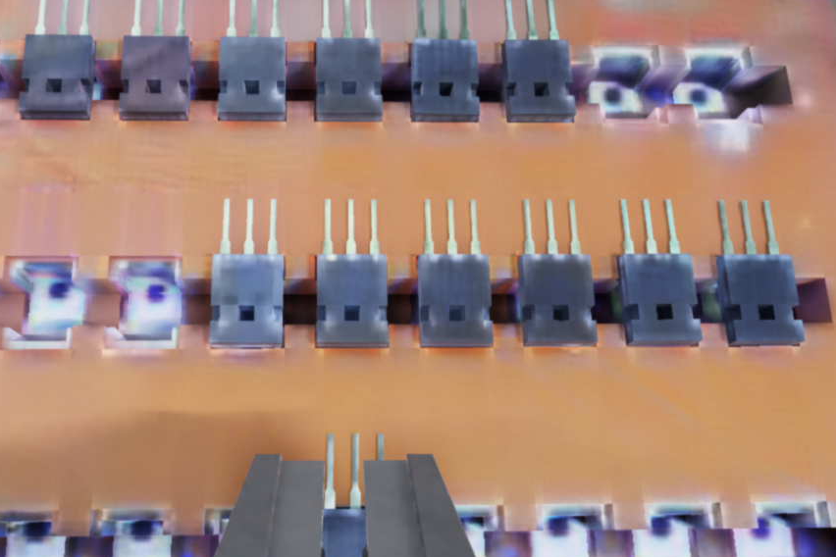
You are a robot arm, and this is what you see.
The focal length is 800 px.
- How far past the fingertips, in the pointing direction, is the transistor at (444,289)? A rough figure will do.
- ~5 cm
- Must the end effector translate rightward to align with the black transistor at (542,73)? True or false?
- true
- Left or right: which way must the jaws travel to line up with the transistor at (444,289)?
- right
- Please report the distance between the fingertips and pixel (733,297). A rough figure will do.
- ~11 cm
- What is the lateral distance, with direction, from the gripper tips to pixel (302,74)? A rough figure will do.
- left 1 cm
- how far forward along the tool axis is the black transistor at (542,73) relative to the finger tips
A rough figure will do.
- ~8 cm
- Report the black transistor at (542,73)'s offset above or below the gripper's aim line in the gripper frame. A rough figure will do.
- up 7 cm
